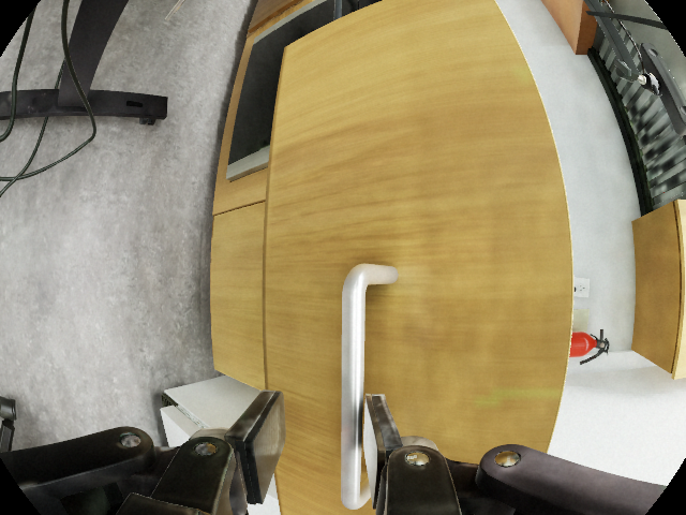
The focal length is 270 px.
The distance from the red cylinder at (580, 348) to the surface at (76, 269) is 144.5 centimeters.
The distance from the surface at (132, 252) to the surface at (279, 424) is 77.7 centimeters.
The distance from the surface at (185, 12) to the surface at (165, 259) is 97.0 centimeters.
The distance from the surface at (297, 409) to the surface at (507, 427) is 10.8 centimeters.
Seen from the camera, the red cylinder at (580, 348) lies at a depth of 59.3 centimeters.
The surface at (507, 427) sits 7.9 centimeters from the camera.
